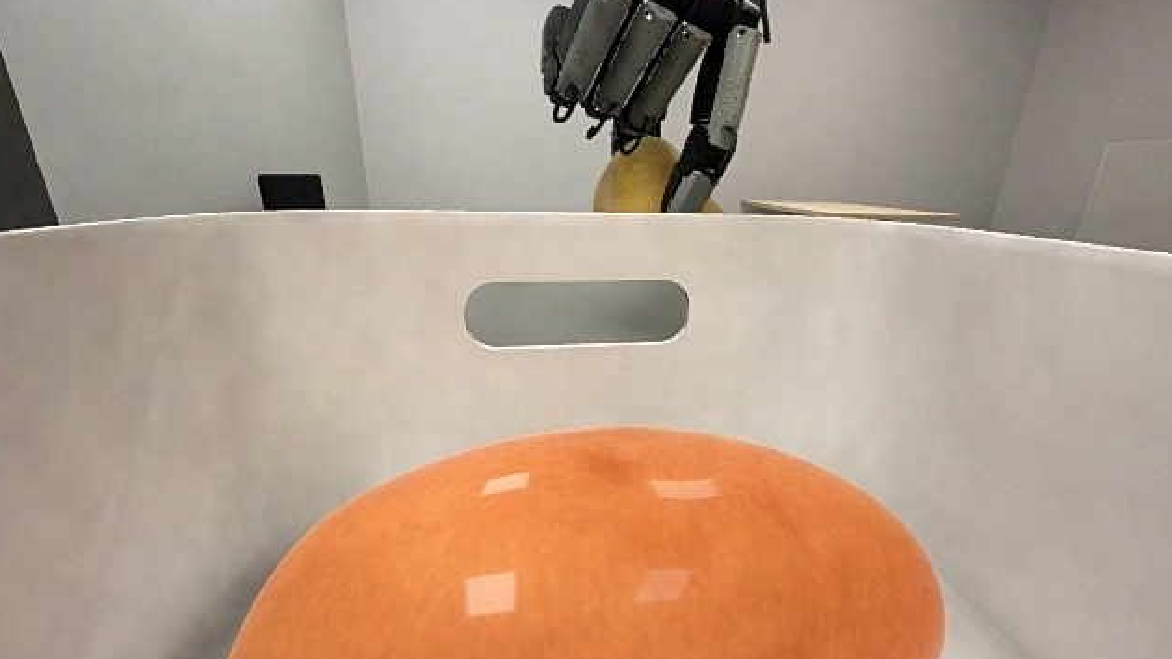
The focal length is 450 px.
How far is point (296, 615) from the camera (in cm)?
5.8
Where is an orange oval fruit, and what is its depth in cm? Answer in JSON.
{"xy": [405, 628], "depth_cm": 5.3}
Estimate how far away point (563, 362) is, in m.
0.144
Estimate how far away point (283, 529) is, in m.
0.125
